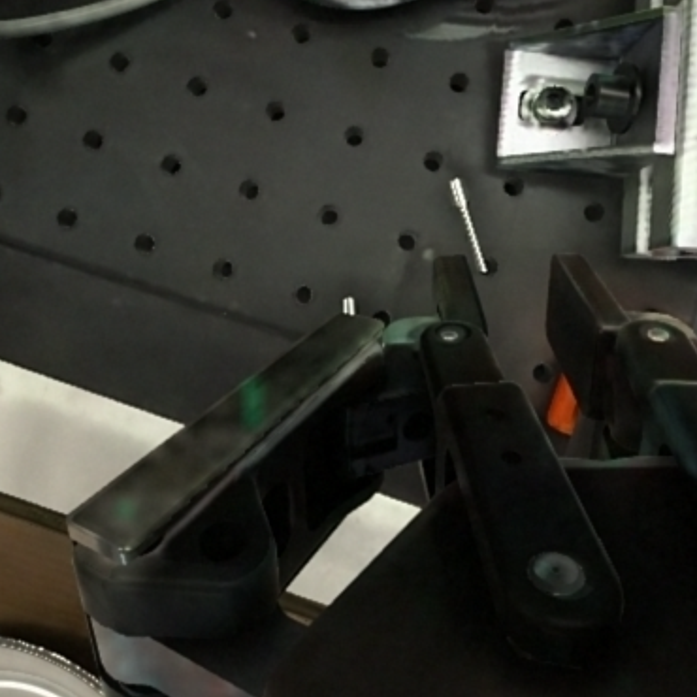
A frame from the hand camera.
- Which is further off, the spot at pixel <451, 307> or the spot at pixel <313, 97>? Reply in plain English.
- The more distant is the spot at pixel <313, 97>.
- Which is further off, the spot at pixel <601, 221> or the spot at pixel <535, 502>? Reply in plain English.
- The more distant is the spot at pixel <601, 221>.
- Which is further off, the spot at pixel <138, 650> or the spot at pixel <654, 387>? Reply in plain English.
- The more distant is the spot at pixel <654, 387>.
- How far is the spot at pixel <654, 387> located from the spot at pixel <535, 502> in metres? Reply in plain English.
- Best guess: 0.04 m.
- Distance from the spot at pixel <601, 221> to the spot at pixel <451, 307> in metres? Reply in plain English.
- They're about 0.10 m apart.
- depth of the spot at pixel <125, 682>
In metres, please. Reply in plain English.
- Estimated at 0.09 m.
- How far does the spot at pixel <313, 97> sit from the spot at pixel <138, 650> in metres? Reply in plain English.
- Looks like 0.17 m.
